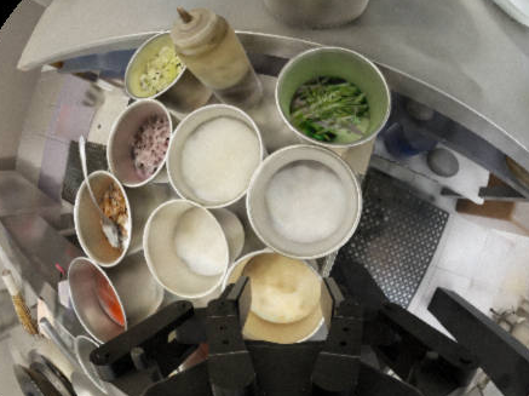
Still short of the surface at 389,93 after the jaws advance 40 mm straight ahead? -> yes
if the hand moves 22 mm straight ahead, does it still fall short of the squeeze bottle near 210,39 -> yes
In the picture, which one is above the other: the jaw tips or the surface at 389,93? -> the surface at 389,93
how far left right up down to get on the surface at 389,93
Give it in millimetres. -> 109 mm to the right, 172 mm up
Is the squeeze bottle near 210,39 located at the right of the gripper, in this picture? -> no
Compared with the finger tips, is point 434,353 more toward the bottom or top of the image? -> bottom
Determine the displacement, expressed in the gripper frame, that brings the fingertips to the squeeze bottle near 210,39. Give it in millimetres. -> 73 mm to the left, 217 mm up, 51 mm forward
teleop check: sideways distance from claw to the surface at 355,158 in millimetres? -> 105 mm to the right
